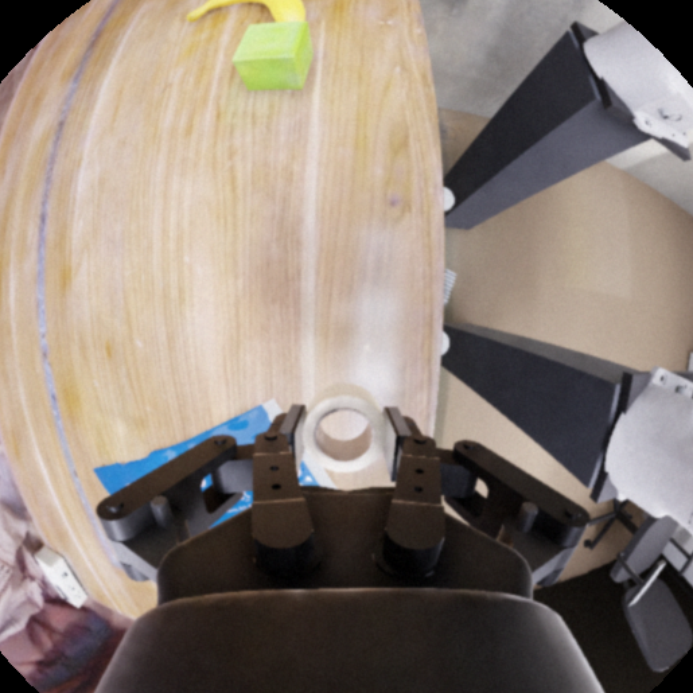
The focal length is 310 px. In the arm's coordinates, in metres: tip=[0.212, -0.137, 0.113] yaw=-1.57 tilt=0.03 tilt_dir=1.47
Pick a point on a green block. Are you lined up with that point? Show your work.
Green block: pixel (285, 63)
Where the gripper would land: (347, 374)
Offset right in the image: about -0.056 m
Offset up in the image: about 0.268 m
Image right, in the arm's axes = (cos(yaw), sin(yaw)) = (cos(-1.57), sin(-1.57)) = (0.001, -1.000)
Image up, in the arm's axes = (-sin(yaw), cos(yaw)) = (1.000, 0.001)
Move = offset right * image right + offset up * image up = -0.056 * (0.001, -1.000) + 0.268 * (1.000, 0.001) = (0.268, 0.056) m
Target = tip + move = (0.212, -0.137) + (0.268, 0.056) = (0.480, -0.081) m
Distance to move = sqrt(0.268^2 + 0.056^2) = 0.274 m
Lined up (within 0.02 m)? 0.274 >= 0.02, so no
